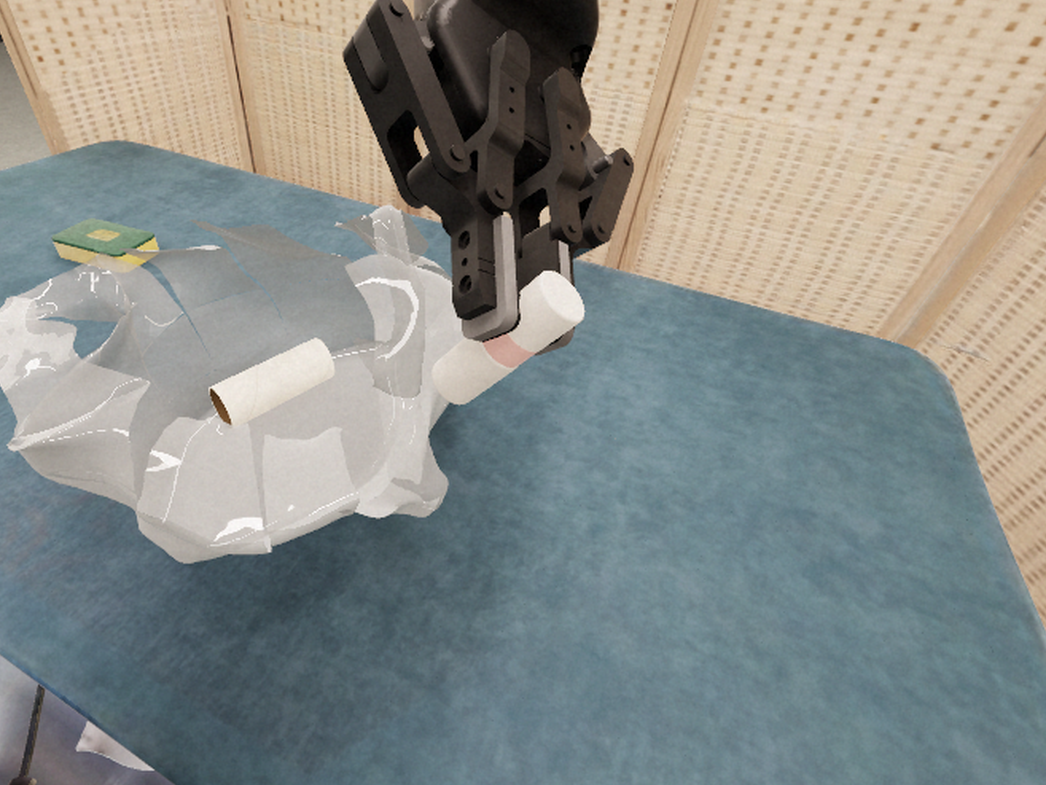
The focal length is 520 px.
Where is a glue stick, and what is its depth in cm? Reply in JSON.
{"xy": [464, 365], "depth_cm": 18.5}
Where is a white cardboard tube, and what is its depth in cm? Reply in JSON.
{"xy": [274, 379], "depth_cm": 47.7}
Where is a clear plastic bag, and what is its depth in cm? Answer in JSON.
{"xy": [174, 468], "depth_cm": 31.5}
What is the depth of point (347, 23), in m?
1.070
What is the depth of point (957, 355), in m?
0.857
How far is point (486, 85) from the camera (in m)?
0.181
